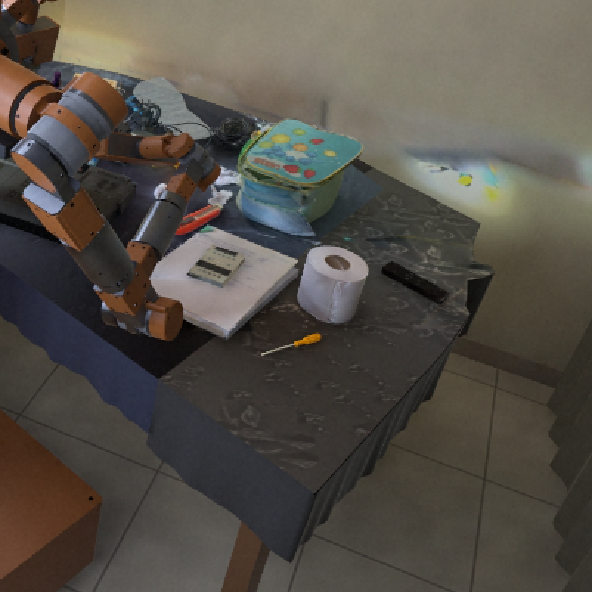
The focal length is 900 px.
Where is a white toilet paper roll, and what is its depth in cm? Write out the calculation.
Position in the image: (322, 296)
Opposite edges: (319, 320), (342, 248)
Apparent span = √((342 - 319)² + (320 - 248)²) = 76 px
Actual span ≈ 14.6 cm
Distance from the camera = focal length · actual span / apparent span = 900 · 14.6 / 76 = 172.9 cm
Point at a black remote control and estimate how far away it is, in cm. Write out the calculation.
Position in the image: (439, 294)
Opposite edges: (384, 265), (446, 299)
Apparent span = √((446 - 384)² + (299 - 265)²) = 71 px
Actual span ≈ 13.9 cm
Distance from the camera = focal length · actual span / apparent span = 900 · 13.9 / 71 = 176.2 cm
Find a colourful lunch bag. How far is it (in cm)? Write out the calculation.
Position in the image: (300, 146)
Opposite edges: (239, 155), (337, 192)
Apparent span = √((337 - 239)² + (192 - 155)²) = 105 px
Actual span ≈ 23.0 cm
Distance from the camera = focal length · actual span / apparent span = 900 · 23.0 / 105 = 197.1 cm
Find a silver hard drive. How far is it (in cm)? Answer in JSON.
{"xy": [222, 260], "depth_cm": 173.2}
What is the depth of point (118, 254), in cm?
121.3
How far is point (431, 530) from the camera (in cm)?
225.8
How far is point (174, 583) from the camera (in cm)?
203.4
